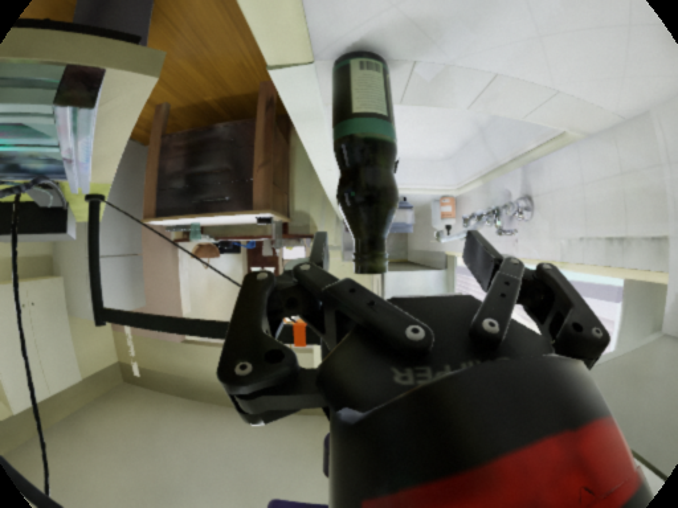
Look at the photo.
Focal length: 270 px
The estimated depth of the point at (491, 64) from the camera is two hundred thirty-one millimetres.
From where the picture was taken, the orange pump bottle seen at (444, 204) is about one thousand one hundred twelve millimetres away.
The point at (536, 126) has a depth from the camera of four hundred sixty-eight millimetres.
